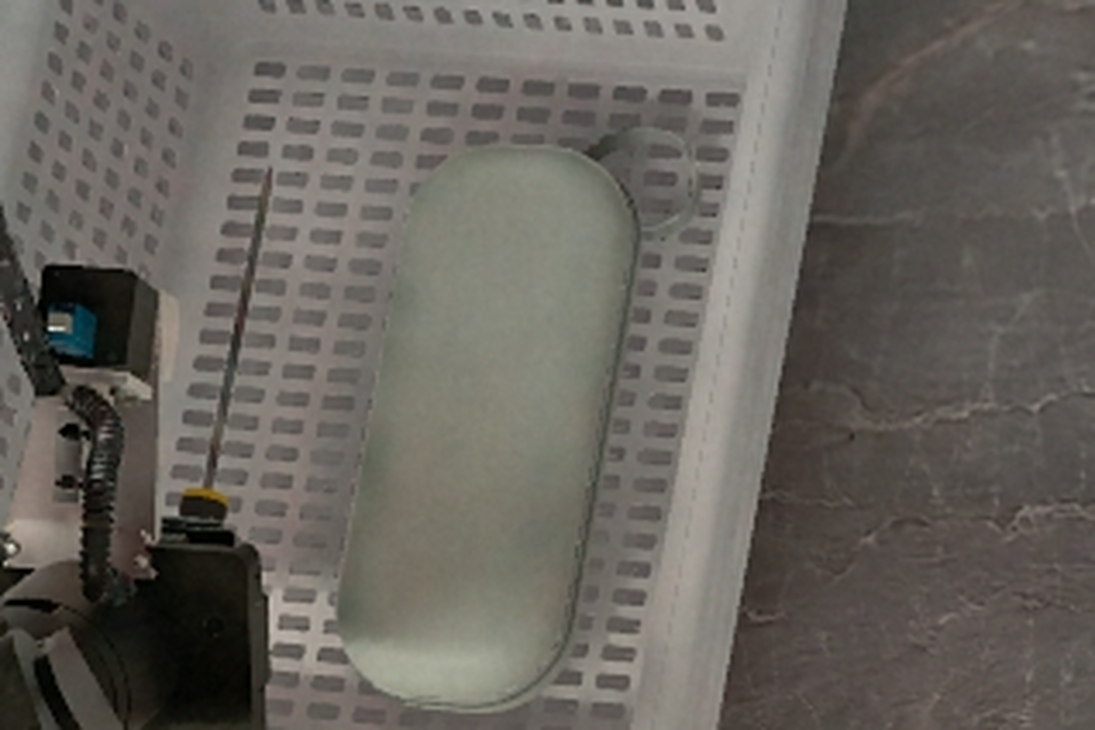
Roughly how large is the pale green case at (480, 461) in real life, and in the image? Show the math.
Actual span ≈ 18.8 cm
Opposite edges: (412, 705), (569, 148)
Span in pixels = √((569 − 412)² + (705 − 148)²) = 579 px
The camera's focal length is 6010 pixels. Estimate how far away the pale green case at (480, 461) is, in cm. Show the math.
Distance from the camera = focal length × actual span / span in pixels = 6010 × 18.8 / 579 = 195.1 cm
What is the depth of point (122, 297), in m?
1.793
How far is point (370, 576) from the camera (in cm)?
190.8
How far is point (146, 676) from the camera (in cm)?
179.2
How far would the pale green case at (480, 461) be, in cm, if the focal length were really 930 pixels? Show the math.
Distance from the camera = focal length × actual span / span in pixels = 930 × 18.8 / 579 = 30.2 cm
